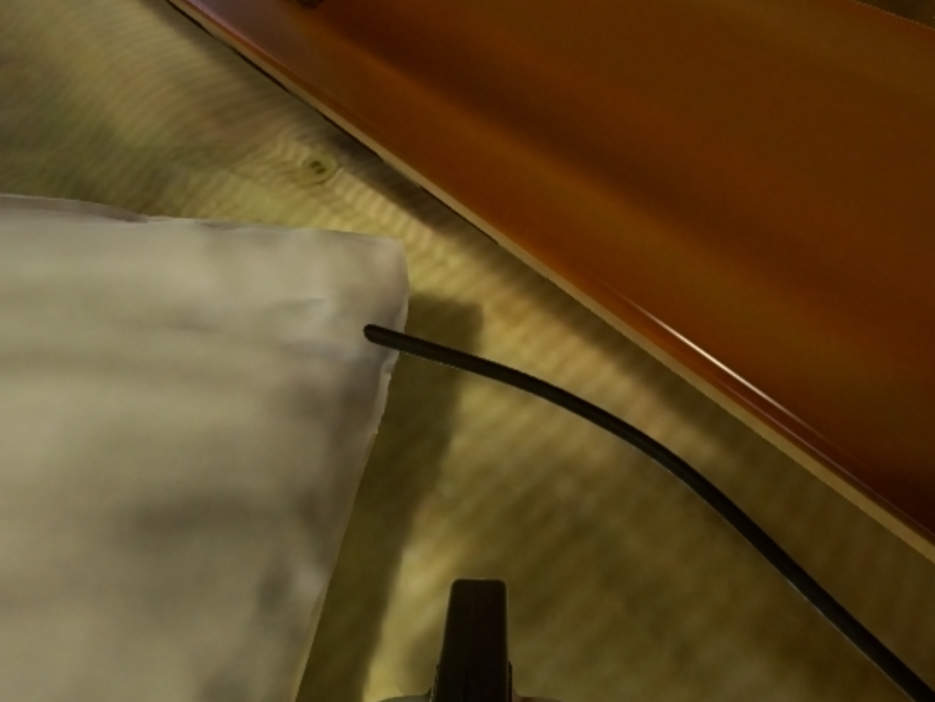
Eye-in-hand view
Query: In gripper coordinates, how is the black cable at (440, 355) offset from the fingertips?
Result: 1.0 cm to the left, 5.5 cm up and 1.4 cm forward in the gripper frame.
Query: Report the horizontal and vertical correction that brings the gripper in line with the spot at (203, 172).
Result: Shift 14.2 cm to the left and 12.1 cm up.
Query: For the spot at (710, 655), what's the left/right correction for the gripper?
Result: From here, 5.9 cm to the right.
